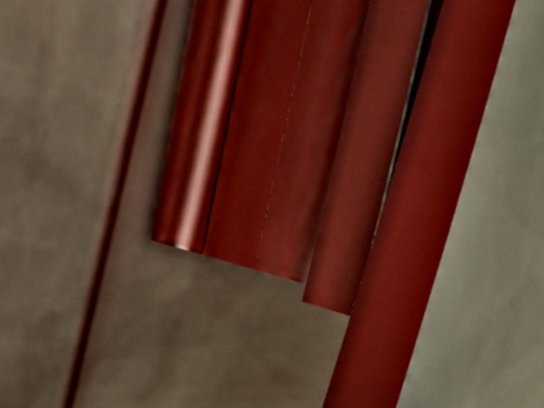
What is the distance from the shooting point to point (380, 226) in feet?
0.338

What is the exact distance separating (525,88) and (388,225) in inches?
0.97

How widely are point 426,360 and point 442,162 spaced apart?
0.071 ft

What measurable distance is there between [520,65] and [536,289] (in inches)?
1.77

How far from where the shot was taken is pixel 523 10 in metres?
0.104

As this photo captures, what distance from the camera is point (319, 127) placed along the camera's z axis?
0.420ft

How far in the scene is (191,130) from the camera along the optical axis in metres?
0.135

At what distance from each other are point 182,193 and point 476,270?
0.146ft

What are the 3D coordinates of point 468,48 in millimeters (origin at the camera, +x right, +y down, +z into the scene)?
(21, -17, 102)

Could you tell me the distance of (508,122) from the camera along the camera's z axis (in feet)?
0.355

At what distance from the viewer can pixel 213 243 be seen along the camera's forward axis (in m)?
0.134

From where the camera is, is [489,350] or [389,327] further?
[489,350]

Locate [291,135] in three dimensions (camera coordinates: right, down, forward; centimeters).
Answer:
(0.3, -0.9, 12.9)

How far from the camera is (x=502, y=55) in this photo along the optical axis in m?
0.101

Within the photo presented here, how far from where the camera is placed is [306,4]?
0.128 metres

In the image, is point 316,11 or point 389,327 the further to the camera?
point 316,11

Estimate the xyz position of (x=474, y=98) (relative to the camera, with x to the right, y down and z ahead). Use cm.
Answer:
(2.1, -1.1, 10.1)

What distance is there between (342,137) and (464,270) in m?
0.027

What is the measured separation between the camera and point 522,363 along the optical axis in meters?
0.145

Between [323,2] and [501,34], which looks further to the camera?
[323,2]
